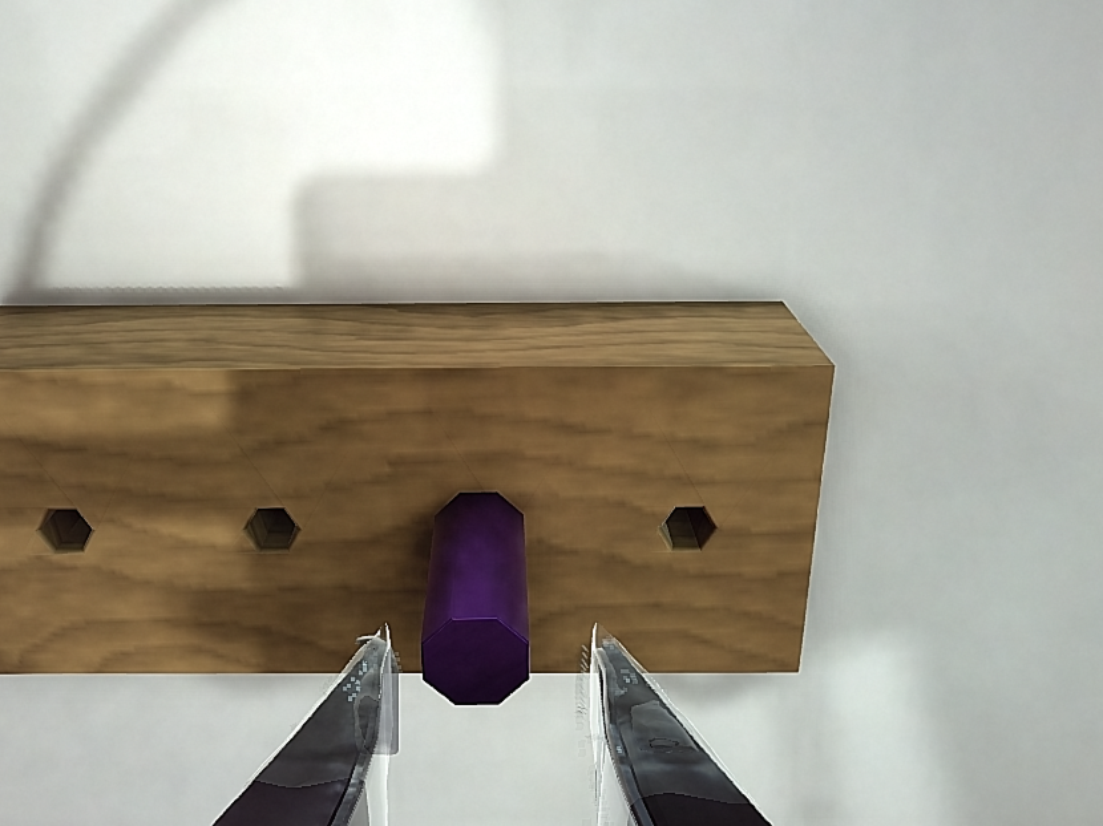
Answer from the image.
The breadth of the purple peg seen at (483,627) is about 1 cm.
In camera coordinates, the purple peg seen at (483,627) has a depth of 10 cm.
